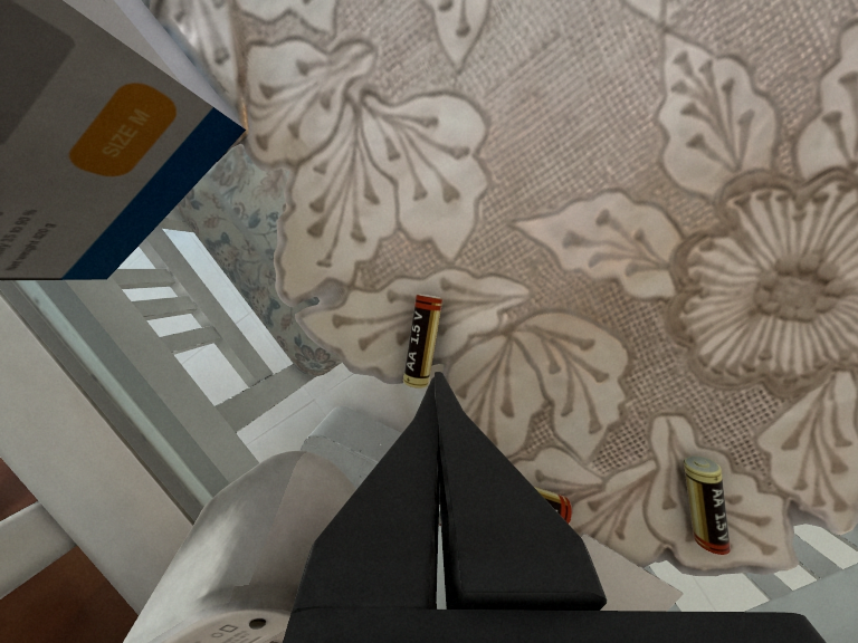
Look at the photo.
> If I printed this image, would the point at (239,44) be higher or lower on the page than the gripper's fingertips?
Higher
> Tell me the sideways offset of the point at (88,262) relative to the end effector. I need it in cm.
19.0 to the left
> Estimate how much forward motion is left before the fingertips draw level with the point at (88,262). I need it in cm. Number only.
5.7
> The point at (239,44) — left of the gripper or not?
Yes
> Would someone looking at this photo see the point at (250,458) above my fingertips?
No
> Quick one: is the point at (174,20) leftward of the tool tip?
Yes
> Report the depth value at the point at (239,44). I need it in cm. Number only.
13.9
